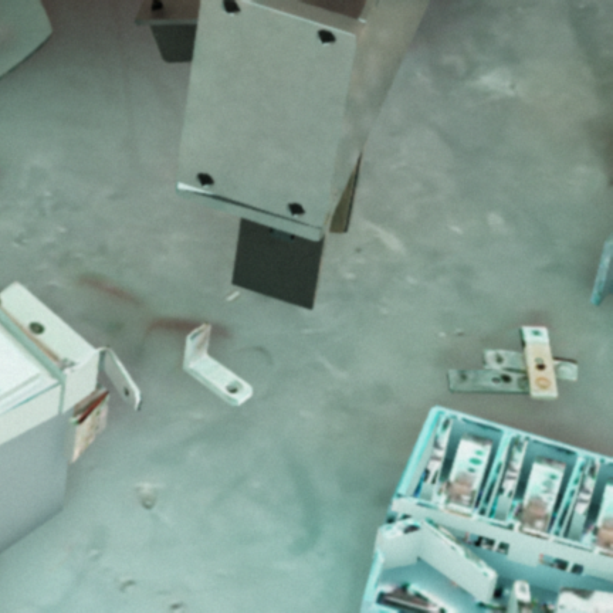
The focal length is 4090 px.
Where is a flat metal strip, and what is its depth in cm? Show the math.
Pixel: (491, 356)
Edges: (482, 359), (524, 362)
Size in pixels = √((524 - 482)² + (362 - 359)²) = 42 px
True size ≈ 1.3 cm
Depth = focal length · true size / size in pixels = 4090 · 1.3 / 42 = 126.6 cm
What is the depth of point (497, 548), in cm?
118.8
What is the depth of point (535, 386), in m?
1.270
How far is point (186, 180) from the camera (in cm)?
114.1
